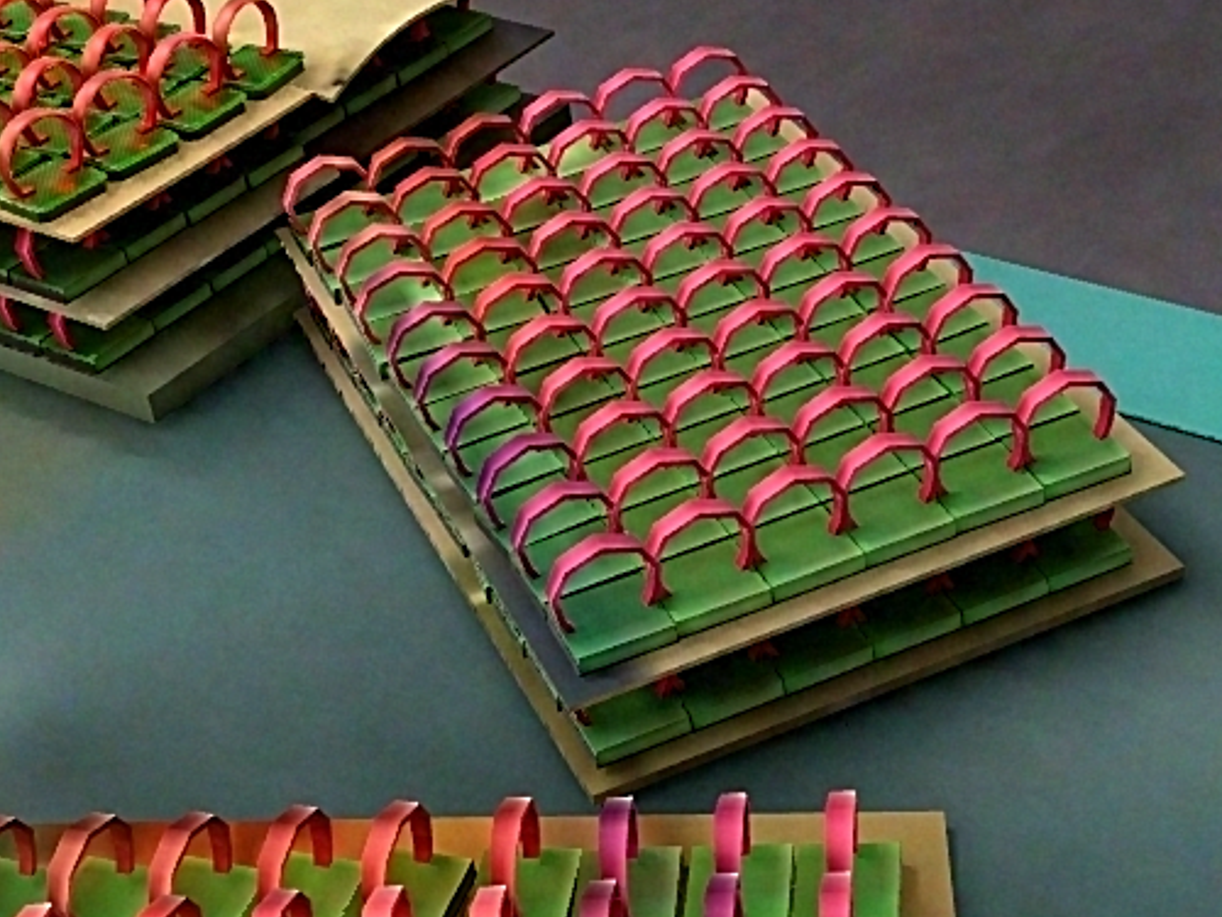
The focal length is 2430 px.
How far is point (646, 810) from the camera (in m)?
1.034
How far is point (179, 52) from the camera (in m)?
1.379
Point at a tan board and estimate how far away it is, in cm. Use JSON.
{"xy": [951, 651], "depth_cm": 109.0}
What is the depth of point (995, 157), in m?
3.024
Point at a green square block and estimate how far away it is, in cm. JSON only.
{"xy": [270, 69], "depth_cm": 135.1}
